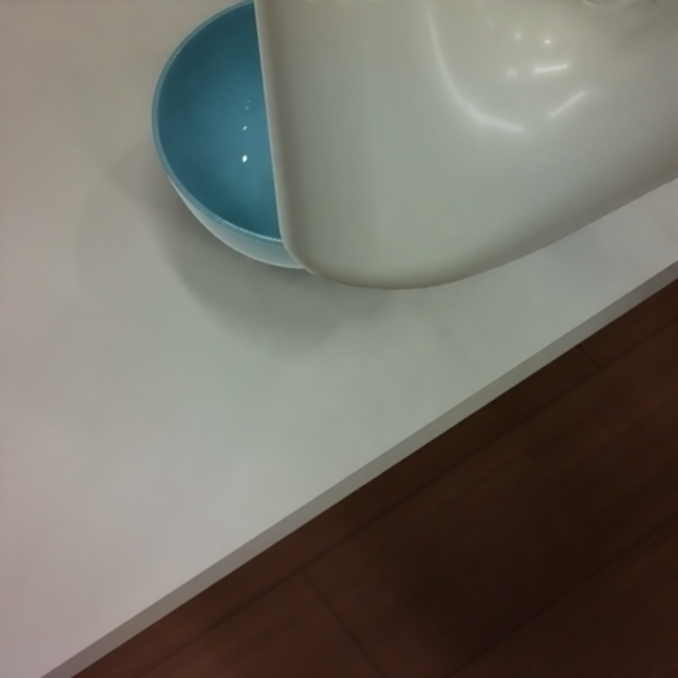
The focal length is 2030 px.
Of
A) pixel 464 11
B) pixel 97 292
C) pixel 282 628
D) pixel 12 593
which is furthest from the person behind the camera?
pixel 282 628

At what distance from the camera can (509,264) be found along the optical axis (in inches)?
40.70

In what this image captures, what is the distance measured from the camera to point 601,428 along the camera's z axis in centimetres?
181.6

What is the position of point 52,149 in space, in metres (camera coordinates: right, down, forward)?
(-0.149, -0.098, 1.055)

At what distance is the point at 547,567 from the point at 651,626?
0.101 metres

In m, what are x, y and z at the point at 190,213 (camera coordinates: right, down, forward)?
(-0.076, -0.064, 1.041)

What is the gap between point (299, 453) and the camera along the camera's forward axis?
0.980m

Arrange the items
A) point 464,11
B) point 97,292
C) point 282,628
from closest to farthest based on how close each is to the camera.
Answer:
point 464,11 → point 97,292 → point 282,628

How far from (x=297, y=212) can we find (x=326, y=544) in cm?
131.1

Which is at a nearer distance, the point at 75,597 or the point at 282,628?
the point at 75,597

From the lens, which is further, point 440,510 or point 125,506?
point 440,510

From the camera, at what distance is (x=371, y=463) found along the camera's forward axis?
98.3 cm

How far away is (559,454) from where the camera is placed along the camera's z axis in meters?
1.803

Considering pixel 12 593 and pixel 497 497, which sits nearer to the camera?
pixel 12 593

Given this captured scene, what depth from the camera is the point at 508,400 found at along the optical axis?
1.826 meters

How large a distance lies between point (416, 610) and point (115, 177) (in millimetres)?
770

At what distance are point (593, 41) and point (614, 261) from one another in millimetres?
609

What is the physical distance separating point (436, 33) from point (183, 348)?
58.9 centimetres

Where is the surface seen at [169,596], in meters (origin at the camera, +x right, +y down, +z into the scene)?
(-0.079, 0.120, 0.948)

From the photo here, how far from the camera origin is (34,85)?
1.074 m

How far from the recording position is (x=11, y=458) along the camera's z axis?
38.29 inches

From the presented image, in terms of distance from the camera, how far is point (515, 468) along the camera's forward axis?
1794mm

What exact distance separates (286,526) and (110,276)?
15.8 cm
